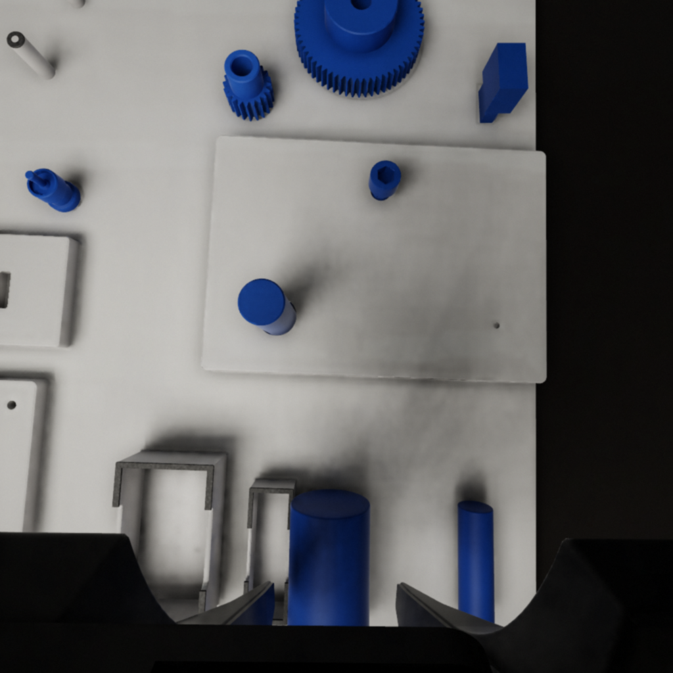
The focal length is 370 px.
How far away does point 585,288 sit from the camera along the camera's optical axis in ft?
0.614

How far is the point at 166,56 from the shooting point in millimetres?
185

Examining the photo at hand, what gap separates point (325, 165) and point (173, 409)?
131 mm

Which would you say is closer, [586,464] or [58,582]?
[58,582]

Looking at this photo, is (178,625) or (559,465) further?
(559,465)

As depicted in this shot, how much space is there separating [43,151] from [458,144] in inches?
7.91

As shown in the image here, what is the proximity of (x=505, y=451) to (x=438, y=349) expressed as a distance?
0.060 m

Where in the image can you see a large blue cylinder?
[319,541]

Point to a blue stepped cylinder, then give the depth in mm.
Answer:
(60, 200), 171 mm

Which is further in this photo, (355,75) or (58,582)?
(355,75)

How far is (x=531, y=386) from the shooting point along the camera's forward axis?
17.6cm

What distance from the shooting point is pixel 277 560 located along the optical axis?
0.168 metres

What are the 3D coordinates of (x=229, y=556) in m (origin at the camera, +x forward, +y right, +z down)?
(0.168, -0.048, 0.099)

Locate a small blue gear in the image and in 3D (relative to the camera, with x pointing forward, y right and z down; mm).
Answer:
(252,85), at (166, -37, -111)

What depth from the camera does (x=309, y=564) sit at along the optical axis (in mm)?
138

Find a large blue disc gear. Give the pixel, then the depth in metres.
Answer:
(372,43), 0.172 metres

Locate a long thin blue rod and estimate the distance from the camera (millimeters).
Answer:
(475,545), 156 millimeters

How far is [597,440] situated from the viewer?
0.182m

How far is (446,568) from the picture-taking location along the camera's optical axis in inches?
6.66

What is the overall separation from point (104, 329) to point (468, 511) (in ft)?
0.598

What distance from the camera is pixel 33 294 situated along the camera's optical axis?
0.167 m

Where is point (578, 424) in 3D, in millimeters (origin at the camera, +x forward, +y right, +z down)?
(182, 118, 43)
